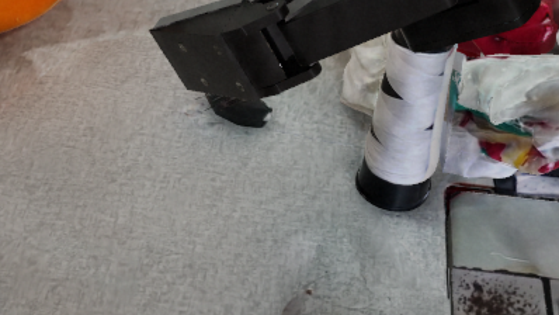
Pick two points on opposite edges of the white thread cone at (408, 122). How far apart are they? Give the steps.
Real size ≈ 4.2 cm
Endpoints: (373, 114), (442, 131)
Size in the image = √((442 − 373)² + (131 − 114)²) = 71 px
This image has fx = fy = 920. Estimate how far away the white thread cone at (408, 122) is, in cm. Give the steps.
Depth = focal length × real size / size in the image = 920 × 4.2 / 71 = 54.4 cm
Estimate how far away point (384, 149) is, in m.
0.546
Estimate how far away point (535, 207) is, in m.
0.580
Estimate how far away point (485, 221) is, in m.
0.567
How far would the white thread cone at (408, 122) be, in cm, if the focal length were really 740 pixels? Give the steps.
Depth = focal length × real size / size in the image = 740 × 4.2 / 71 = 43.8 cm
